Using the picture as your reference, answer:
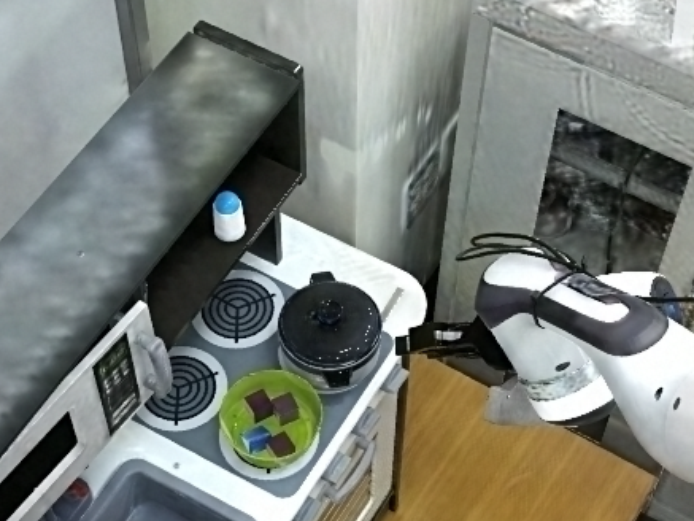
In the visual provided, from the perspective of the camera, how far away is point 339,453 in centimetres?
177.1

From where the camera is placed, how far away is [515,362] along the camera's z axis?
4.624 ft

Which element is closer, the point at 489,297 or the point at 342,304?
the point at 489,297

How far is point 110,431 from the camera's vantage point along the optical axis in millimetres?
1487

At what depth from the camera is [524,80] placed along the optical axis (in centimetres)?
197.2

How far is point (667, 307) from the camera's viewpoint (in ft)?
4.688

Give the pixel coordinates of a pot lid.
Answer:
(347, 334)

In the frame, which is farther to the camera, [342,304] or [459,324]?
[342,304]

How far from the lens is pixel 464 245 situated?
2.318 metres

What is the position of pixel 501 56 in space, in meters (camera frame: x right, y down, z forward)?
(0.205, -0.271, 1.963)

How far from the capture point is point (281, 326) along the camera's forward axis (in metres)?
1.749

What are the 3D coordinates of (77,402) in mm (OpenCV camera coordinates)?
(-254, 134, 1394)

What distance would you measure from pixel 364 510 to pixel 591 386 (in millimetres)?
790

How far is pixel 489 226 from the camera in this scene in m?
2.247

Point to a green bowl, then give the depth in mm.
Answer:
[229,418], 1728 mm

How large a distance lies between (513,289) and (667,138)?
2.081ft

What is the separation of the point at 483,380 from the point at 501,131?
642 millimetres

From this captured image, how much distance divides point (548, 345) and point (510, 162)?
0.768 m

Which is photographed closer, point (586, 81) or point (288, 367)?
point (288, 367)

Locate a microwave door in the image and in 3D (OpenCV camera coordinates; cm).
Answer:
[2,505], at (-32.3, 23.0, 138.8)
